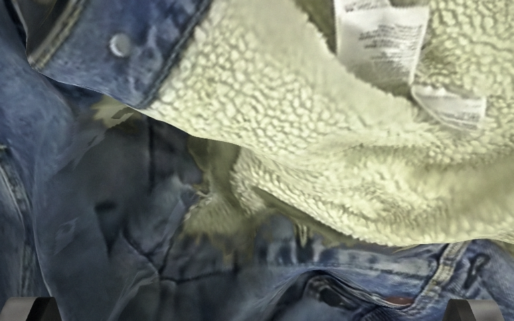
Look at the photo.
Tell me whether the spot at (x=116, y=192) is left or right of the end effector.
left
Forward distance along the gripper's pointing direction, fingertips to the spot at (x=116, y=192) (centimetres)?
approximately 20.6 cm
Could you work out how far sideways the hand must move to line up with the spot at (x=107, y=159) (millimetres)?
99 mm left
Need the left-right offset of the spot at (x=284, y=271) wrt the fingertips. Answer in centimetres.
1.9 cm right
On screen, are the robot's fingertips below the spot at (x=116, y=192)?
yes
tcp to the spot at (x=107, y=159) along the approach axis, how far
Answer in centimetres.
approximately 22.4 cm
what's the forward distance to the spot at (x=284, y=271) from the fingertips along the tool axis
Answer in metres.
approximately 0.173 m
